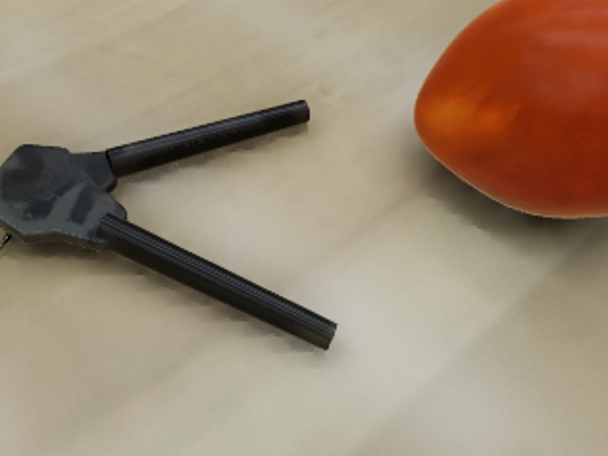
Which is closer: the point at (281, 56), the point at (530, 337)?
the point at (530, 337)
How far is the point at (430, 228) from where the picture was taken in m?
0.134 meters
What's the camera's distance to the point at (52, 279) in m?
0.113 meters
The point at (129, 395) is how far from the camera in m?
0.105 meters
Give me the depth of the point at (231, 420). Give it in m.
0.106 meters
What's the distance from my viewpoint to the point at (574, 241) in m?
0.138 meters
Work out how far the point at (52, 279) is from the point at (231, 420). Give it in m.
0.040 meters
